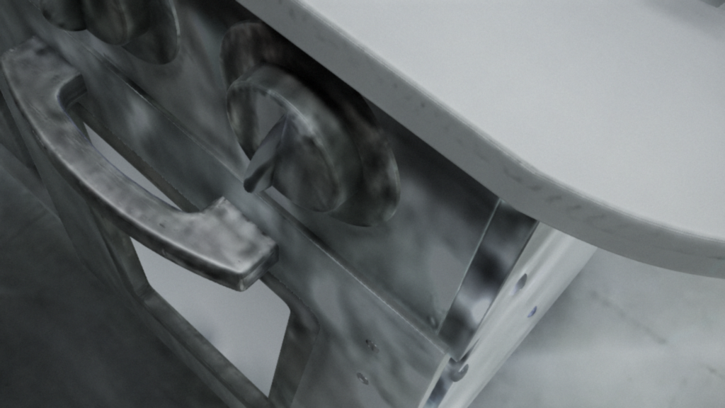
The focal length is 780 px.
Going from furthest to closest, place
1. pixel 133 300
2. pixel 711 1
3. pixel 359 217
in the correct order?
pixel 133 300 > pixel 359 217 > pixel 711 1

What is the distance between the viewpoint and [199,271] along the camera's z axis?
248mm

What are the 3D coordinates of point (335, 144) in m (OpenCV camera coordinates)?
(-0.006, -0.013, 0.173)

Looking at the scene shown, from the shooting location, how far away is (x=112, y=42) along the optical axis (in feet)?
0.709

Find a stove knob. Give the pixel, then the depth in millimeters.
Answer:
(297, 154), 180 millimeters

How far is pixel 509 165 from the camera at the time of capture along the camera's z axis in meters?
0.134

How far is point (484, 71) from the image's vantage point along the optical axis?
14.2 cm

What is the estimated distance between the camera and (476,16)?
0.149 meters

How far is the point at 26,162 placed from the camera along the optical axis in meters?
0.429

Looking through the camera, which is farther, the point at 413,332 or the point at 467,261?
the point at 413,332

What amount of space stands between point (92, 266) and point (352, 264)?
0.332 meters

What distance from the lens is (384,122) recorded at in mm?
165

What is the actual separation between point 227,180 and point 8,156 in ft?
1.259

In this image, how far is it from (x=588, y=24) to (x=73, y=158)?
0.575ft

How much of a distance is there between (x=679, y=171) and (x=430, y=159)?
1.93 inches

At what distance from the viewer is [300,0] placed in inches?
5.79

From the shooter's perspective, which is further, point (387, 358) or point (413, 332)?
point (387, 358)

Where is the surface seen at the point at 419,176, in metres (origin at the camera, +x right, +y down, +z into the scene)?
(0.012, -0.006, 0.169)
